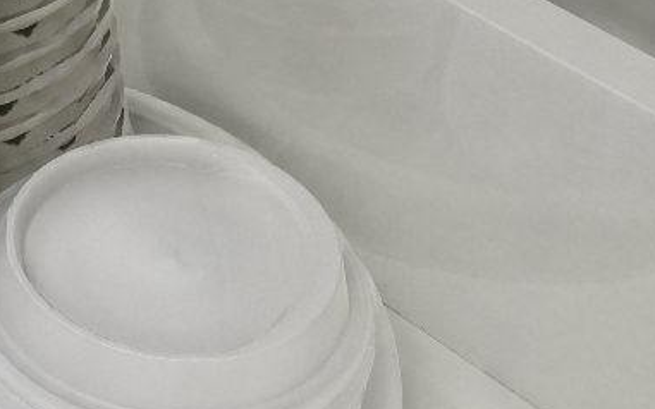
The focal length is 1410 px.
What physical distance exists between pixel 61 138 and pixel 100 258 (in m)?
0.06

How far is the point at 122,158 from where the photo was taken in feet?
1.03

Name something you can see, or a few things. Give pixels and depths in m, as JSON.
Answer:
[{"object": "white ribbed cylinder", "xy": [184, 238], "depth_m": 0.301}]

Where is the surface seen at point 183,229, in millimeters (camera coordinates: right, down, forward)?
(-31, 5, 303)

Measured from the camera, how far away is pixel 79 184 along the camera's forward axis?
30.8 cm

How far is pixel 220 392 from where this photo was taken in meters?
0.27

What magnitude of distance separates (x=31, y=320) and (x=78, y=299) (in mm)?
12

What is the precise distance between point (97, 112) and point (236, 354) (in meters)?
0.10

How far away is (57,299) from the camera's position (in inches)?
11.03

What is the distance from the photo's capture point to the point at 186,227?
304 millimetres

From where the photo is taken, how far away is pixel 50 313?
0.27 m

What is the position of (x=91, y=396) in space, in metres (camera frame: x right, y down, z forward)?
(-0.045, 0.037, 0.269)

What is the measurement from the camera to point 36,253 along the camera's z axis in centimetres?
28.9

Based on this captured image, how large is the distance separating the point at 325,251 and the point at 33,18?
0.281 ft

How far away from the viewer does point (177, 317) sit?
282mm
